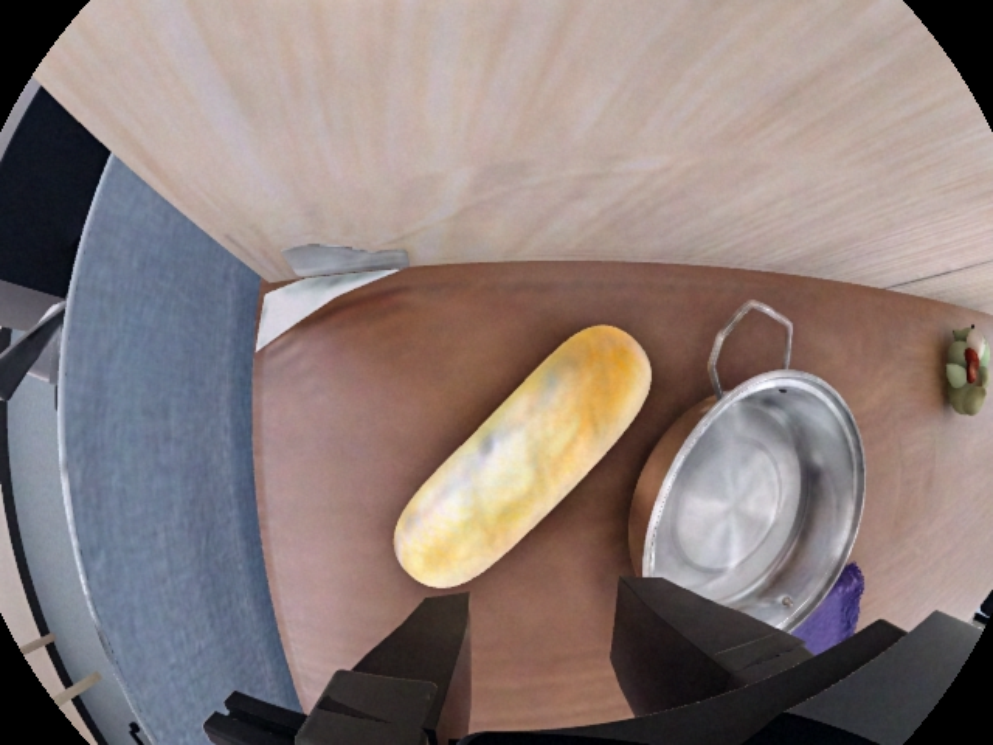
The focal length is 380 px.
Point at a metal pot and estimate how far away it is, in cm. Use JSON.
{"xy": [756, 520], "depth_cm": 12.2}
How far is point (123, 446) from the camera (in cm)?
8.2
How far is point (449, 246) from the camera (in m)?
0.11
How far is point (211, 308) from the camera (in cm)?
13.4
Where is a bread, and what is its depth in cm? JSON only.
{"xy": [452, 517], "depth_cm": 9.9}
